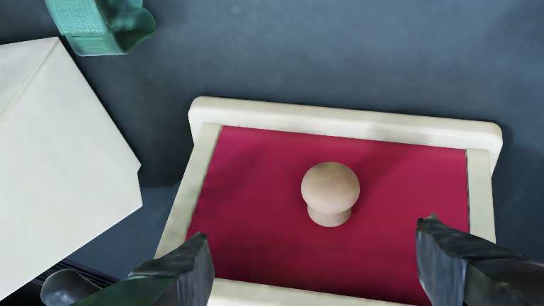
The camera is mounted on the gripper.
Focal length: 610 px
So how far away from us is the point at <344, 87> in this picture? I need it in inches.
The depth is 11.2in.
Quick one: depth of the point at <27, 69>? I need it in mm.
Close to 274mm.
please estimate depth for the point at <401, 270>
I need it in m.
Roughly 0.240m from the viewpoint.
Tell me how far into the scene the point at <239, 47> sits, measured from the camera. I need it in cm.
Looks like 27.7cm.
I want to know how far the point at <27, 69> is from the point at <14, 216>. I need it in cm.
That's roughly 6.7cm.
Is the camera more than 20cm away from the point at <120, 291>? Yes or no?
No.
